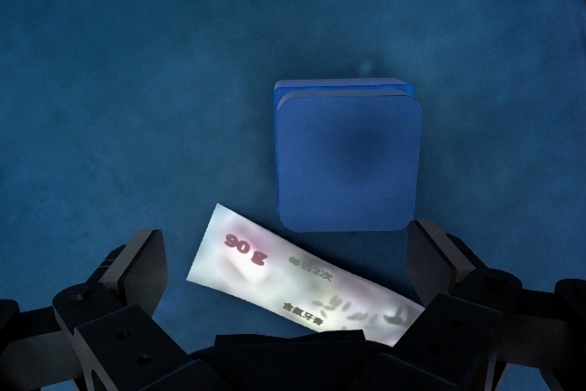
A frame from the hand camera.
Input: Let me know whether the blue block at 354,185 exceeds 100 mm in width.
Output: Nope
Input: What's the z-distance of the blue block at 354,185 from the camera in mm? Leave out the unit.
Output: 182
